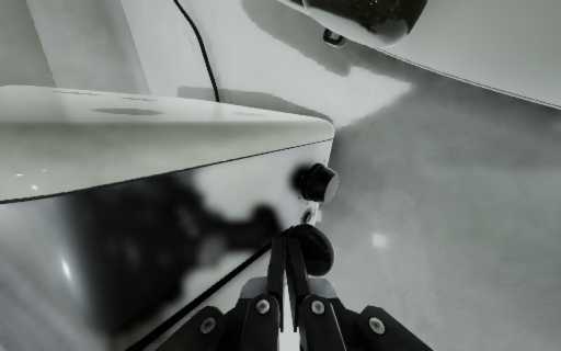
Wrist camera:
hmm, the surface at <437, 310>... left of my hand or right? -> Right
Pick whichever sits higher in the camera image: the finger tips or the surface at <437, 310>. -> The finger tips
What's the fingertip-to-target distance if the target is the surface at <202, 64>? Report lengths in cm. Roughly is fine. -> 30 cm
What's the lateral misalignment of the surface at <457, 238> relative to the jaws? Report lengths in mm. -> Right: 124 mm
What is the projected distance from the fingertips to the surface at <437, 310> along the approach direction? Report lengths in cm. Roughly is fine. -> 1 cm
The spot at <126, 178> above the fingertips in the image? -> Yes
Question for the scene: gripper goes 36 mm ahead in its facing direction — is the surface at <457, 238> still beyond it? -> No
